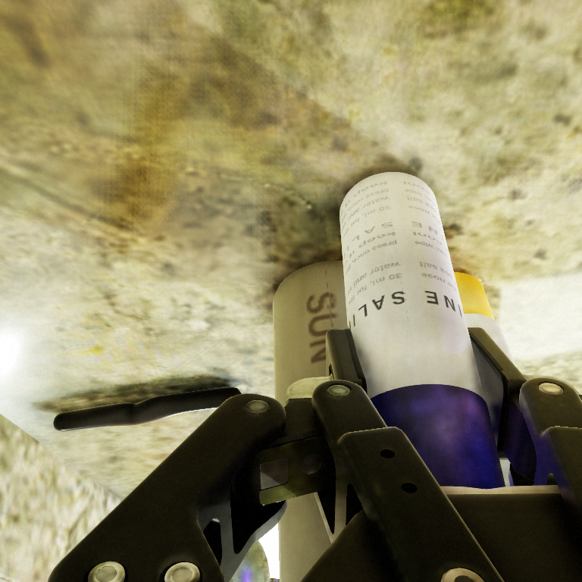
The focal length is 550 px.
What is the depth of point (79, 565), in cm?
7.7
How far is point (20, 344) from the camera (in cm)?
26.7
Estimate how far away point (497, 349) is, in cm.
14.8
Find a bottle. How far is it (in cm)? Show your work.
Pixel: (392, 223)
Edge pixels: (346, 307), (456, 280)
Size in pixels = sqrt((456 - 346)**2 + (307 - 280)**2) = 113 px
Actual size ~ 3.3 cm
Depth = focal length * actual size / size in pixels = 550 * 3.3 / 113 = 16.1 cm
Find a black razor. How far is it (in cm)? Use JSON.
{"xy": [105, 414], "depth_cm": 30.4}
